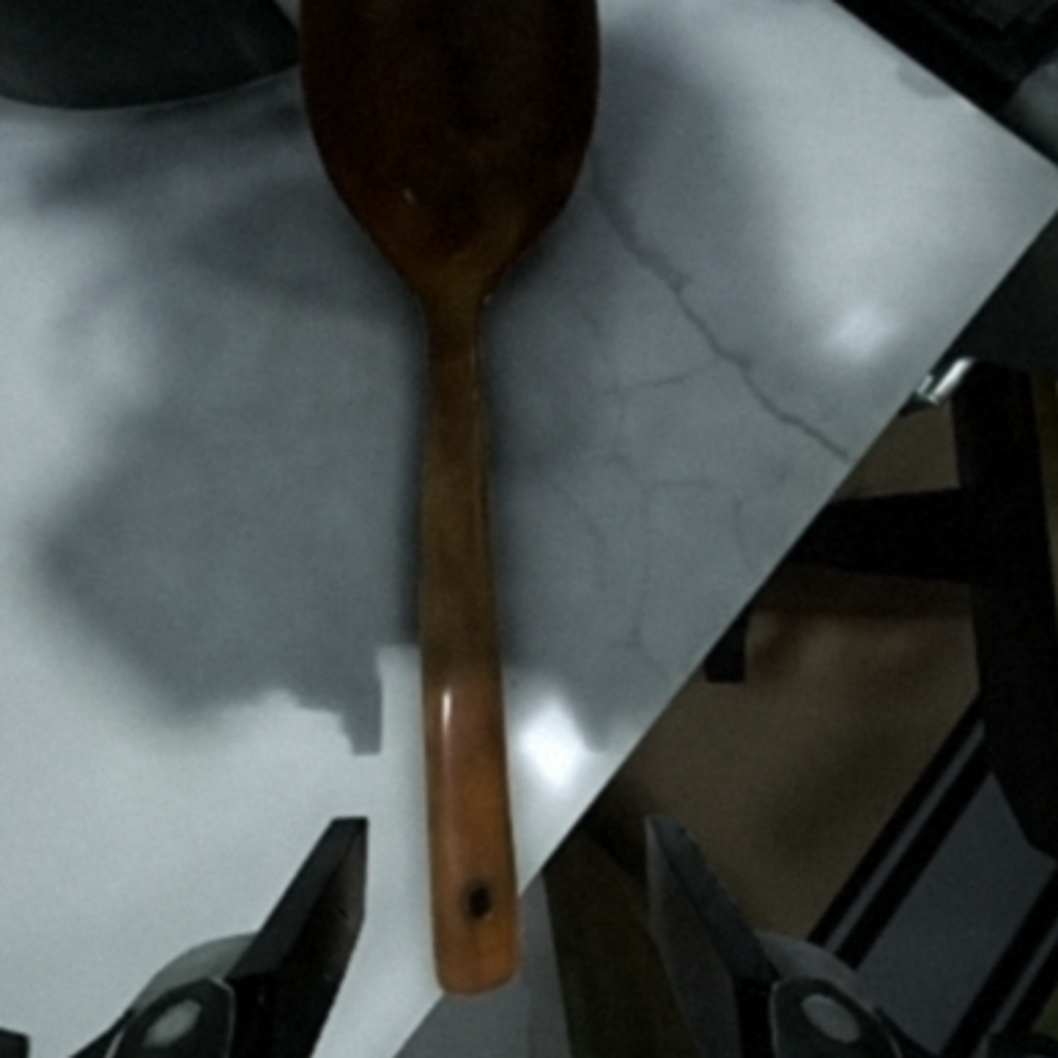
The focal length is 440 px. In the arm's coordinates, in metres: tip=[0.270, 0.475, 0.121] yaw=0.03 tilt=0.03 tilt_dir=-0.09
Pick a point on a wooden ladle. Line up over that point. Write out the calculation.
Wooden ladle: at (437, 94)
Going straight down, the gripper lands at: (502, 785)
Error right in the picture ≈ -0.021 m
Error up in the picture ≈ 0.206 m
Picture right, in the arm's axes = (cos(yaw), sin(yaw)) = (cos(0.03), sin(0.03)) = (1.000, 0.030)
Picture up, in the arm's axes = (-sin(yaw), cos(yaw)) = (-0.030, 1.000)
Move = error right × picture right + error up × picture up = -0.021 × (1.000, 0.030) + 0.206 × (-0.030, 1.000) = (-0.027, 0.205) m
Target = tip + move = (0.270, 0.475) + (-0.027, 0.205) = (0.243, 0.680) m
Distance to move = √((-0.027)² + 0.205²) = 0.207 m
Lined up before the move (within 0.02 m)? 0.207 ≥ 0.02, so no
